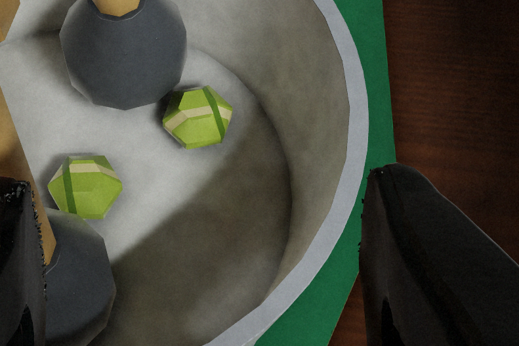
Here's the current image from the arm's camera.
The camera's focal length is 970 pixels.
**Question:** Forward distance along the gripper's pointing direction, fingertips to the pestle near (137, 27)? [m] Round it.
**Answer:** Around 0.13 m to go.

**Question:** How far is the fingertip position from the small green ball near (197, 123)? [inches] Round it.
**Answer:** Estimated at 6 in.

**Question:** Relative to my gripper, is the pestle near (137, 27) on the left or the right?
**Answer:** That's left.

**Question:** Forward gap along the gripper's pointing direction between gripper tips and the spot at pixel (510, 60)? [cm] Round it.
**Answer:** 17 cm in the pointing direction.

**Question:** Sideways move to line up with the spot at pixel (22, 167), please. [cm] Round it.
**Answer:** Estimate: 3 cm left.

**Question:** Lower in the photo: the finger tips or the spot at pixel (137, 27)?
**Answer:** The finger tips are lower in the photo.

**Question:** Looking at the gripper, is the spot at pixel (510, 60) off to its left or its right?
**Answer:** The spot at pixel (510, 60)? right.

